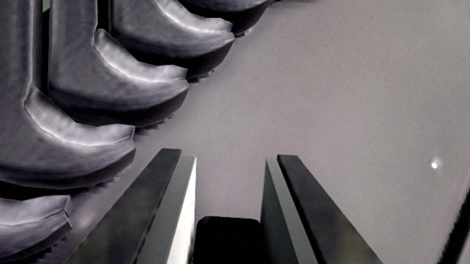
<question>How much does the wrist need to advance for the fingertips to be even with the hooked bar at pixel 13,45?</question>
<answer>Around 1.1 inches</answer>
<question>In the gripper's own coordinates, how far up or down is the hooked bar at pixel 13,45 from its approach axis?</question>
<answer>1.3 inches up</answer>
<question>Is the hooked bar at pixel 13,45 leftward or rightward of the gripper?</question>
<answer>Left</answer>
